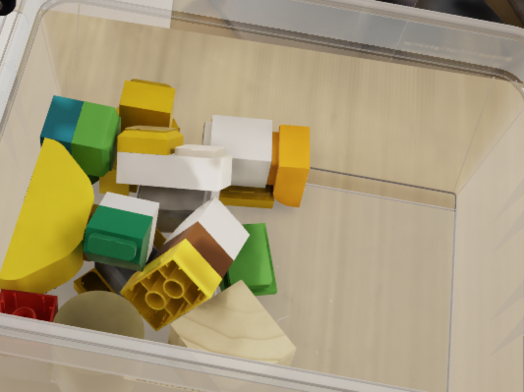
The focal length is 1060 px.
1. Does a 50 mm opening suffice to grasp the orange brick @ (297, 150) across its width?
Yep.
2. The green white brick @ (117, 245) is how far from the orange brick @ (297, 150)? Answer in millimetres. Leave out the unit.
148
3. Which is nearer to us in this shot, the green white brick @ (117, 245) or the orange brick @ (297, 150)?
green white brick
